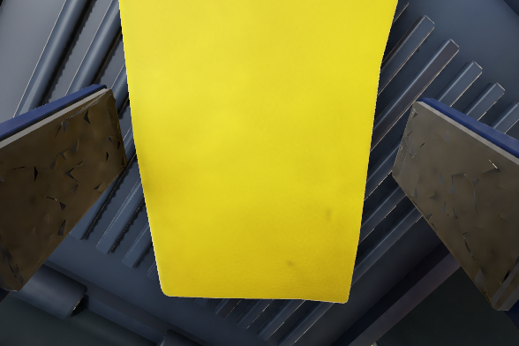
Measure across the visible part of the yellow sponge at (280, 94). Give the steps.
Physical size ~ 6.8 cm
Endpoints: (128, 88), (375, 99)
Size in the image = sqrt((375 - 128)**2 + (99 - 88)**2) = 247 px
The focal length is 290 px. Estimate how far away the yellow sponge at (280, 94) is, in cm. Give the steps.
Distance from the camera = focal length * physical size / size in the image = 290 * 6.8 / 247 = 8.0 cm
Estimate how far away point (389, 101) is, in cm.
10.6
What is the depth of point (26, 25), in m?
0.097
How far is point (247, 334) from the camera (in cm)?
14.2
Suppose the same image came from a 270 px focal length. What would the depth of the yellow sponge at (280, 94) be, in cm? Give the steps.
Distance from the camera = focal length * physical size / size in the image = 270 * 6.8 / 247 = 7.4 cm
